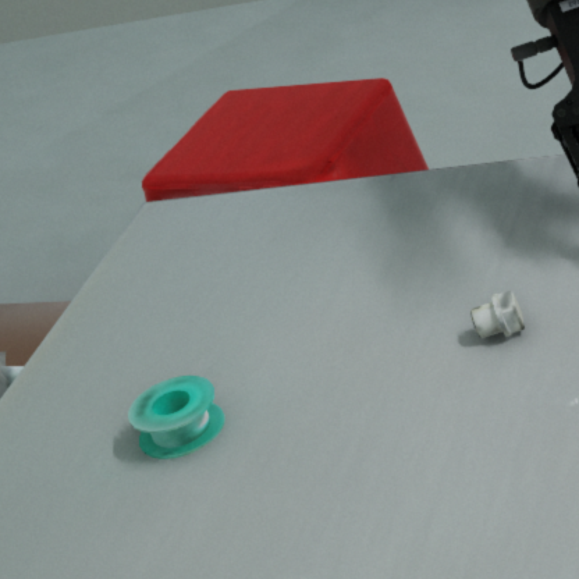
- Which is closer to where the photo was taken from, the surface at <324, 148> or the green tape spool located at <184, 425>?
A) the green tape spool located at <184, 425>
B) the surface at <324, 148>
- A
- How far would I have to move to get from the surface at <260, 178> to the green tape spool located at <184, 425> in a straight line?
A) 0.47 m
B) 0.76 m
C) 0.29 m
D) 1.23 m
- B
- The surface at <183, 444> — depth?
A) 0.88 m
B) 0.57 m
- A
